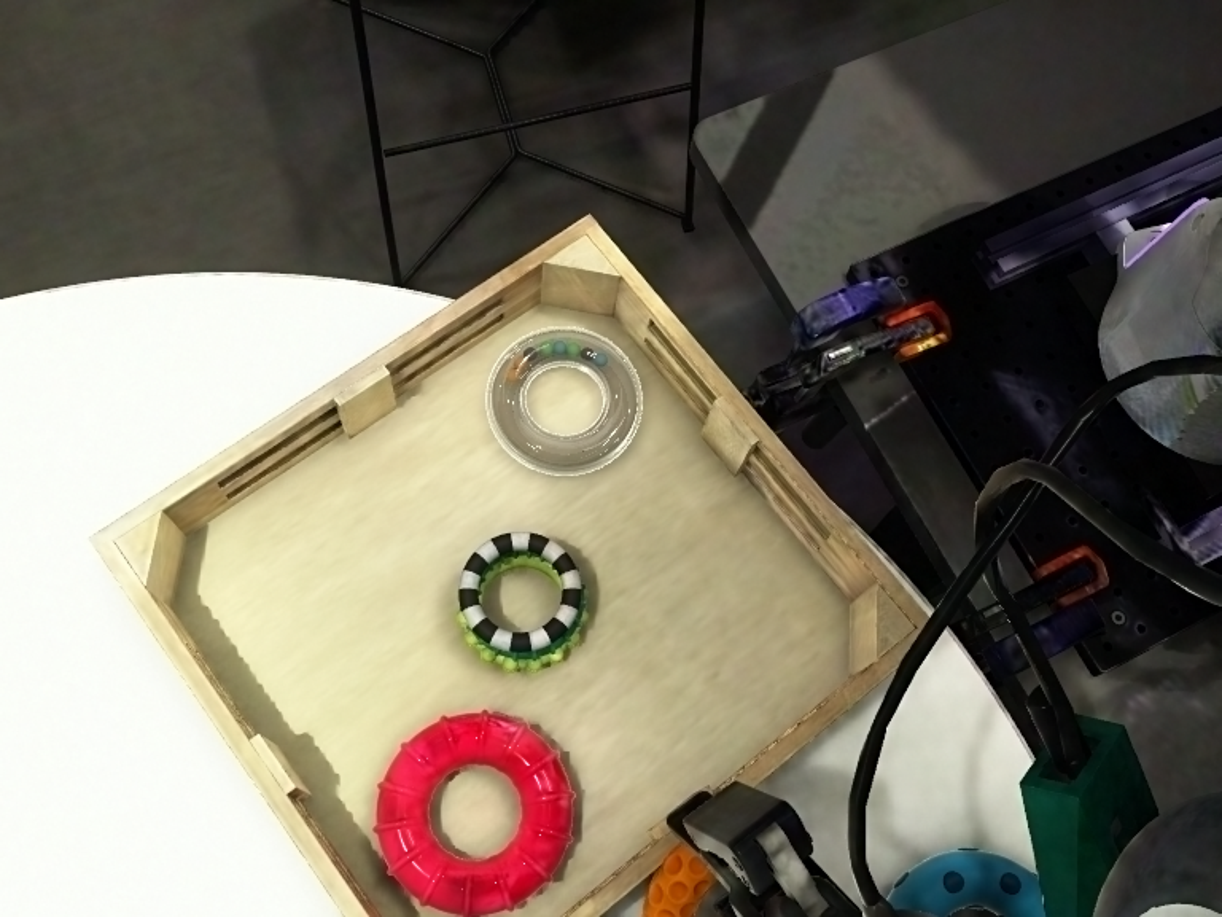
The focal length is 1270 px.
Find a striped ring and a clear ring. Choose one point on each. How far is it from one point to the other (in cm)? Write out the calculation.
Striped ring: pixel (465, 597), depth: about 62.0 cm
Clear ring: pixel (592, 352), depth: about 68.3 cm
Gap in the image plane: about 13.9 cm
Depth gap = 68.3 - 62.0 = 6.3 cm
Total distance = sqrt(gap in the image plane^2 + depth gap^2) = sqrt(13.9^2 + 6.3^2) = 15.3 cm
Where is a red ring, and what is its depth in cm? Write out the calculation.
Pixel: (538, 827)
Edges: (377, 802), (572, 823)
Apparent size = sqrt((572 - 377)^2 + (823 - 802)^2) = 196 px
Physical size: about 9.3 cm
Depth = focal length * physical size / apparent size = 1270 * 9.3 / 196 = 60.3 cm
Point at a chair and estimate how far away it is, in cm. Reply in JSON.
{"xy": [390, 239], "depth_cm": 178.3}
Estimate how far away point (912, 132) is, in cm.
90.6
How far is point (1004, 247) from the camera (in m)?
0.836
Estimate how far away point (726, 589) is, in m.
0.668
